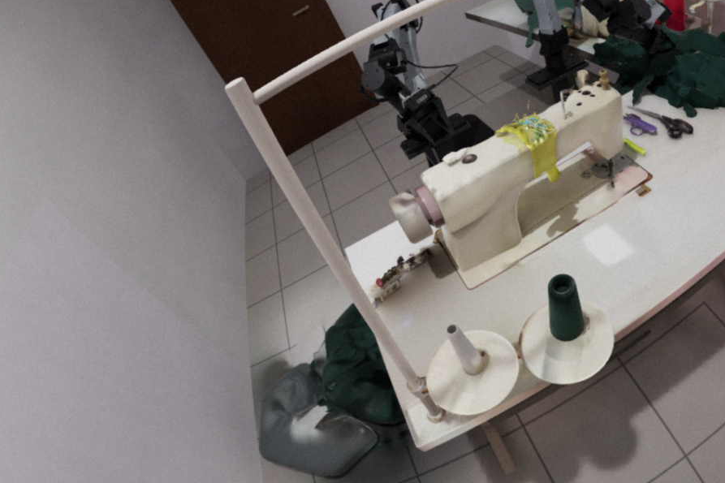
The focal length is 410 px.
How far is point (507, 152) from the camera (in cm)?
69.3
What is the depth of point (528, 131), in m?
0.698
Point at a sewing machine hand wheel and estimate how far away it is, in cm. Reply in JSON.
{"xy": [418, 224], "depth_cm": 71.4}
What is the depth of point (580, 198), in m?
0.831
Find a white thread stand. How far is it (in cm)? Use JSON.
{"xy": [474, 395], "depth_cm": 49.5}
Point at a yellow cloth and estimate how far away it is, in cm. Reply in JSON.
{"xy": [548, 144], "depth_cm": 69.6}
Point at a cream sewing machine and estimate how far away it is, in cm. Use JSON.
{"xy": [486, 230], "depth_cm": 77.5}
